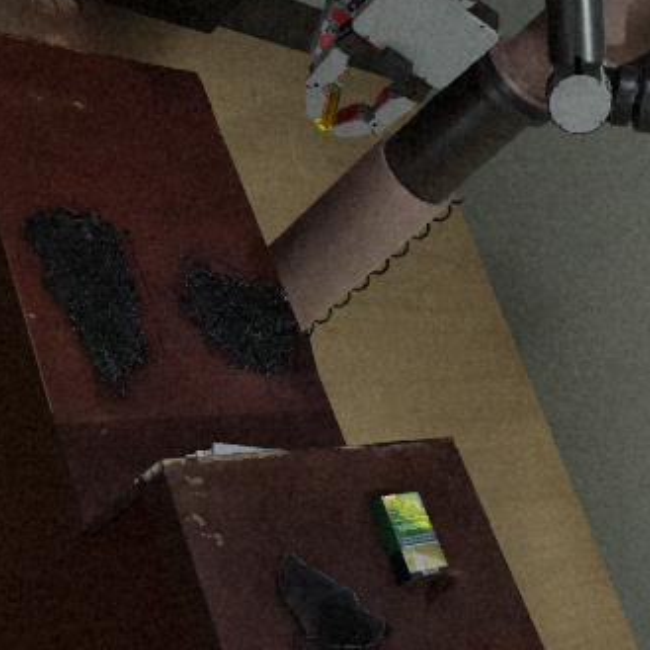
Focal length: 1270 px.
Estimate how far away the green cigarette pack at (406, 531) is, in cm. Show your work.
True span: about 9.7 cm
Endpoints: (393, 496), (424, 580)
Span in pixels = sqrt((424 - 393)^2 + (580 - 496)^2) = 90 px
Depth = focal length * true span / span in pixels = 1270 * 9.7 / 90 = 136.9 cm
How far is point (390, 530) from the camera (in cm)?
139.0
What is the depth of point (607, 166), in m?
3.42
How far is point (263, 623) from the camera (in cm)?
123.8
